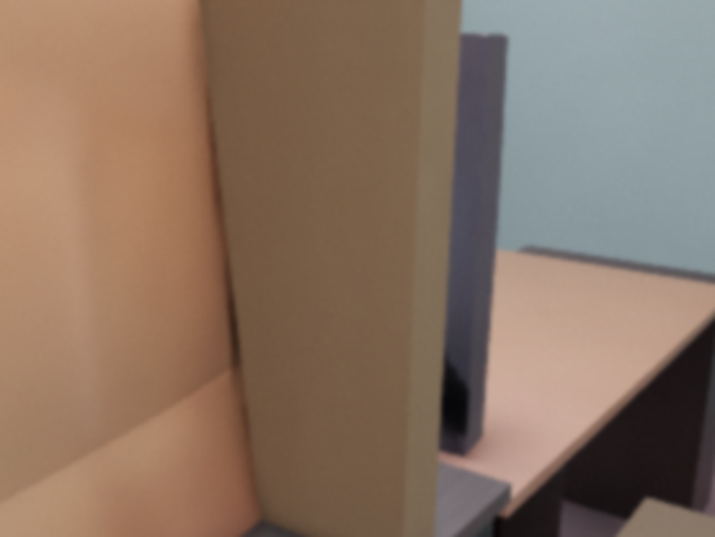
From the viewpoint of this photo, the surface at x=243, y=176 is 38.1 inches away.
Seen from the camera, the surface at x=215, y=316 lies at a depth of 40.7 inches.
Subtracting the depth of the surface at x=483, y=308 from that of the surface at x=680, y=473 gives 43.4 inches.
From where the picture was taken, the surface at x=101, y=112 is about 33.1 inches away.
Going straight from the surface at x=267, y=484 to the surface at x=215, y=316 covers 8.1 inches.
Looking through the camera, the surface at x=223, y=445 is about 40.6 inches away.
